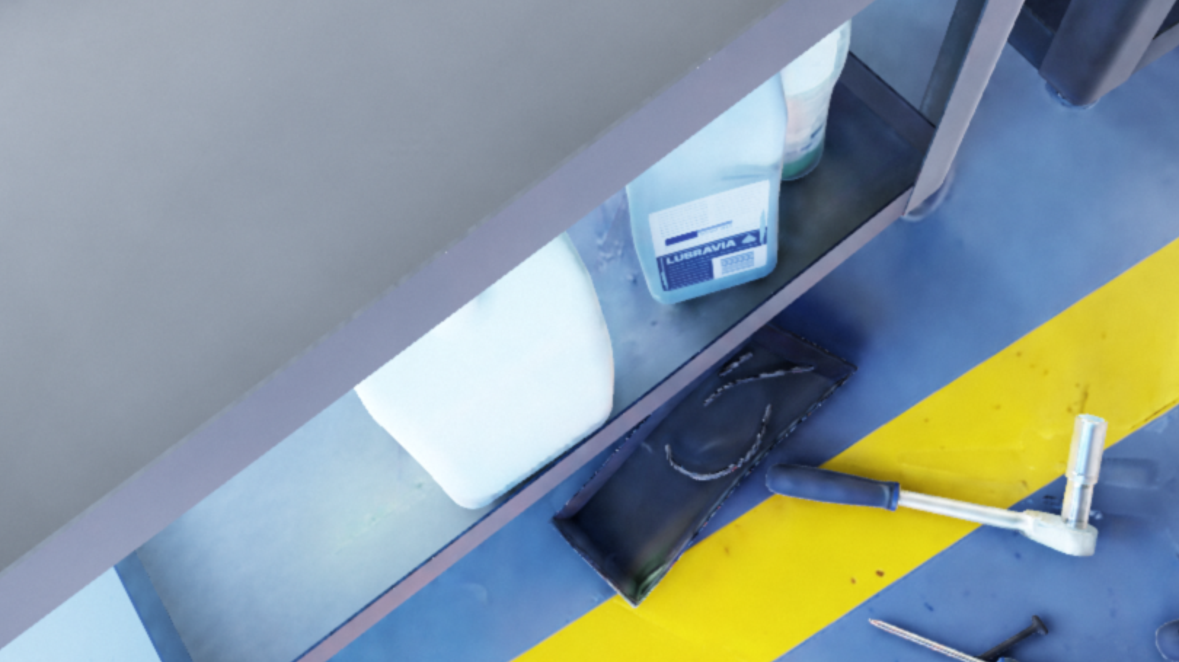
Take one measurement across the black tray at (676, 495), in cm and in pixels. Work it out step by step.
Actual span ~ 25.7 cm
Edge pixels: (590, 565), (806, 340)
Span in the image = sqrt((806 - 590)**2 + (565 - 340)**2) = 312 px
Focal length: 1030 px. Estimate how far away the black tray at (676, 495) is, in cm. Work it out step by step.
Distance from the camera = focal length * actual span / span in the image = 1030 * 25.7 / 312 = 84.8 cm
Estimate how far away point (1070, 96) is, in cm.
87.0
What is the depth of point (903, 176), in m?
0.864
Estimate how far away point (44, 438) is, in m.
0.470
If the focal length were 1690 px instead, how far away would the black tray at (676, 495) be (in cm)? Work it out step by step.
Distance from the camera = focal length * actual span / span in the image = 1690 * 25.7 / 312 = 139.2 cm
